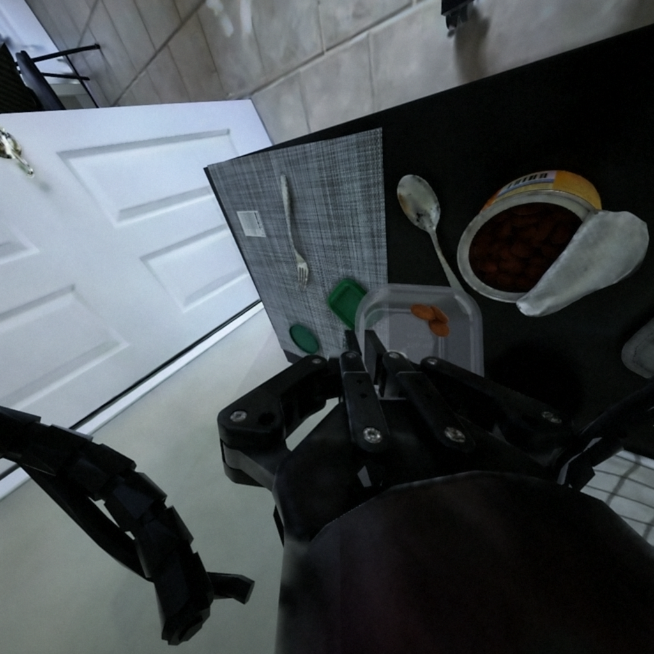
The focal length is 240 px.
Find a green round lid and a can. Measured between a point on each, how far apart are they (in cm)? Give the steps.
Green round lid: pixel (298, 337), depth: about 58.9 cm
Can: pixel (590, 262), depth: about 15.4 cm
Gap across the image: about 24.6 cm
Depth gap = 58.9 - 15.4 = 43.5 cm
Distance = sqrt(gap across the image^2 + depth gap^2) = sqrt(24.6^2 + 43.5^2) = 50.0 cm
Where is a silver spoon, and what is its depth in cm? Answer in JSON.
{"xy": [423, 216], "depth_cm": 26.1}
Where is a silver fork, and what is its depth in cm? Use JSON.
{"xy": [299, 264], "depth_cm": 42.5}
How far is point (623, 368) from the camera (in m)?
0.236
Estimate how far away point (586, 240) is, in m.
0.151
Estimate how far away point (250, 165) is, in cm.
36.4
